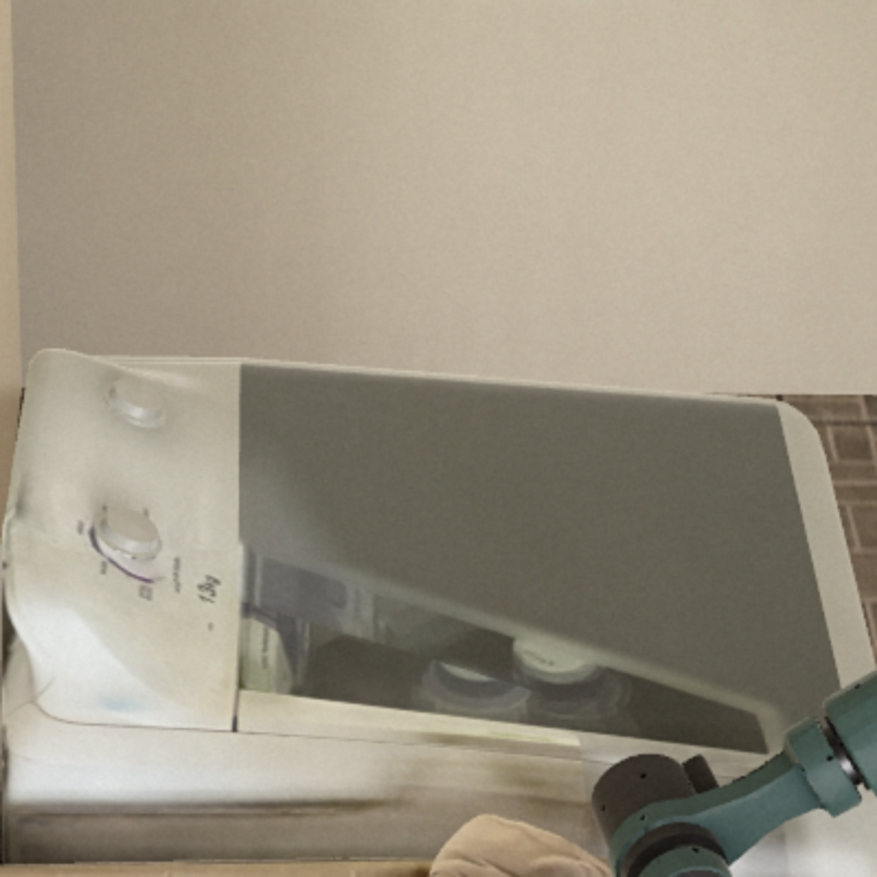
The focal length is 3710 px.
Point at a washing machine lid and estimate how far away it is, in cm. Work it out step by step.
Pixel: (518, 562)
Endpoints: (239, 546), (817, 586)
Apparent size = √((817 - 239)² + (586 - 546)²) = 579 px
True size ≈ 42.7 cm
Distance from the camera = focal length · true size / apparent size = 3710 · 42.7 / 579 = 273.6 cm
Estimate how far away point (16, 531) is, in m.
2.594
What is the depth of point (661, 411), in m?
2.926
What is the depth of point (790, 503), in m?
2.830
